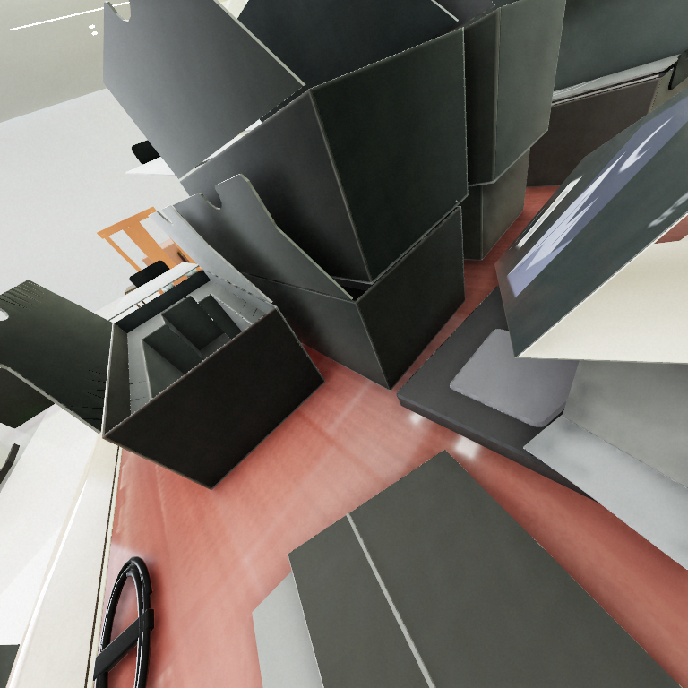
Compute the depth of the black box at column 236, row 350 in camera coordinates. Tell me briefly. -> The depth is 5.1 in.
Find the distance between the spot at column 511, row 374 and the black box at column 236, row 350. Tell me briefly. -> Approximately 5.4 in.
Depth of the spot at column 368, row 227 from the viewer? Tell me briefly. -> Around 4.1 in.
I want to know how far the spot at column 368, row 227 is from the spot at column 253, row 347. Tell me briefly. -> Roughly 3.3 in.
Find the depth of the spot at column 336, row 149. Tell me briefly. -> I'd say 3.3 in.
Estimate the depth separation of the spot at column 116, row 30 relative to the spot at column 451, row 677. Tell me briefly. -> Looks like 1.9 in.
